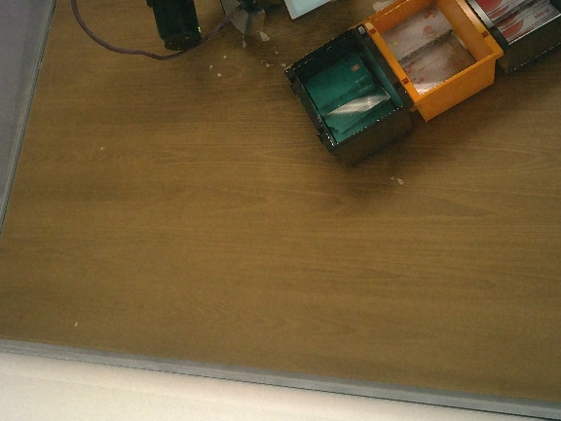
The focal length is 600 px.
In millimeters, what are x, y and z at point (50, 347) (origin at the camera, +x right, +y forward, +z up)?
(-347, 909, -206)

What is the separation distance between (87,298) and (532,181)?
0.647m

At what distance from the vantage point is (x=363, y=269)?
0.781 m

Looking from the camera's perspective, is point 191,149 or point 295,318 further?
point 191,149

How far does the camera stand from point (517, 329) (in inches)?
27.64

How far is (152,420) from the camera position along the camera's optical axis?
197 mm

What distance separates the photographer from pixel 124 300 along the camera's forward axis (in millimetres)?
882

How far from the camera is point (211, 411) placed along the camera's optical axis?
256 millimetres

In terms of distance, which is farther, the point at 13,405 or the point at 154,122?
the point at 154,122

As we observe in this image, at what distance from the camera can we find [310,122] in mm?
866

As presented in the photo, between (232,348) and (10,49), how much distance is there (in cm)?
69.3

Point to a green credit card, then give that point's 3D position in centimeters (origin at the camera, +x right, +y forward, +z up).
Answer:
(330, 81), at (7.2, 85.7, 18.5)

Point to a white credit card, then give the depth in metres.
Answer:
(430, 19), 0.832 metres

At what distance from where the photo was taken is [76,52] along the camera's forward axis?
3.449 feet

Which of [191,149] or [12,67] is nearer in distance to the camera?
[191,149]

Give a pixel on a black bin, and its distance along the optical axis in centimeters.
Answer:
[355,40], 84.3 centimeters

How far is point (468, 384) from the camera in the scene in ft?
2.305

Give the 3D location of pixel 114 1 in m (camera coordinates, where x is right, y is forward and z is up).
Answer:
(-0.291, 1.056, 0.367)

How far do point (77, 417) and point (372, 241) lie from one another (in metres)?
0.632

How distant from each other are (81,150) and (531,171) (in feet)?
2.248
